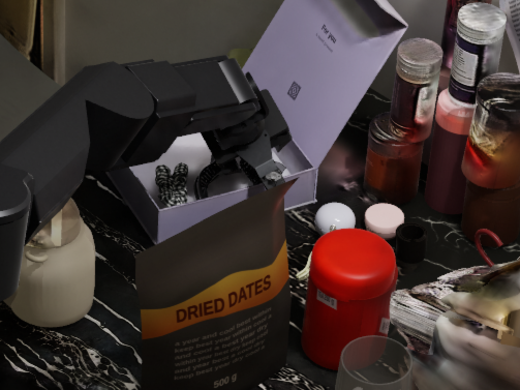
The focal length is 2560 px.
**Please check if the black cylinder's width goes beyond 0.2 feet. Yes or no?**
No

